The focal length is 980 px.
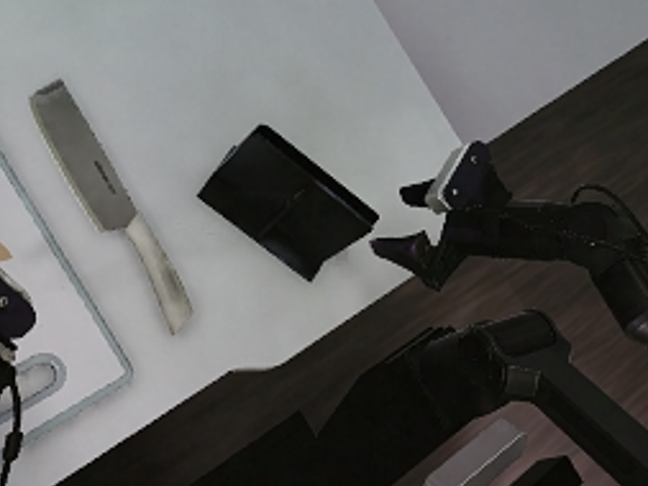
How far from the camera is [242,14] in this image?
1178 mm

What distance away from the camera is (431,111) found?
1.266m

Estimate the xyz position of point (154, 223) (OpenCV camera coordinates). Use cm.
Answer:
(-17.7, -2.0, 104.9)

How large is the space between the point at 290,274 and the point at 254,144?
0.172 meters

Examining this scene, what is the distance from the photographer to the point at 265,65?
1171mm

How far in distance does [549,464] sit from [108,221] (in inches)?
22.34

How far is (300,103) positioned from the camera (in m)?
1.178

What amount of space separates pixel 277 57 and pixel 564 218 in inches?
18.19

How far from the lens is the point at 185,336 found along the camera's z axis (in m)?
1.026

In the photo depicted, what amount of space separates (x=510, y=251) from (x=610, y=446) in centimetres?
20.0

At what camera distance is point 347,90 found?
1215 millimetres

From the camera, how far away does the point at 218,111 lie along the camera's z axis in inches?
44.27

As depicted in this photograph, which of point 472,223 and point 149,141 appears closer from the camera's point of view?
point 472,223

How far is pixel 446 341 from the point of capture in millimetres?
1062

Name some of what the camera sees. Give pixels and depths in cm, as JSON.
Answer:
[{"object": "black knife stand", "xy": [265, 162], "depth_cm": 101.9}]

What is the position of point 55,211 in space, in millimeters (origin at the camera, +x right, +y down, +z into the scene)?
(-269, -32, 1005)

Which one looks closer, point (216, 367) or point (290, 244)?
point (216, 367)

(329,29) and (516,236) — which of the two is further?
(329,29)
